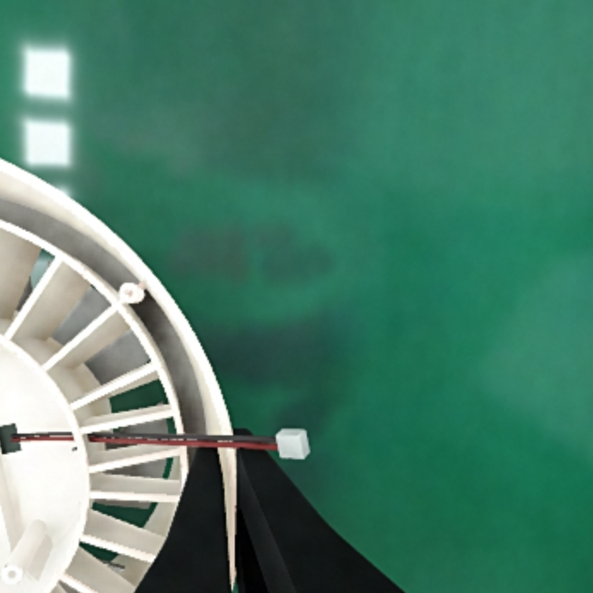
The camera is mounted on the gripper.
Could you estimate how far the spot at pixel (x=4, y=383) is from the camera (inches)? I'd estimate 3.8 inches.
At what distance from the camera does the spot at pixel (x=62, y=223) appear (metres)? Close to 0.097 metres.
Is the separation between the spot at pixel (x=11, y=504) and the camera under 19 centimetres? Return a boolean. True
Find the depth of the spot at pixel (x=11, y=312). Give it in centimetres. 9.3 centimetres or so.
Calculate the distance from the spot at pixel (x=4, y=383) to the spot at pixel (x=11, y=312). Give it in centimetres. The distance is about 2.1 centimetres.
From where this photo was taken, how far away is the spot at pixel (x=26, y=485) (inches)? Depth: 3.9 inches.
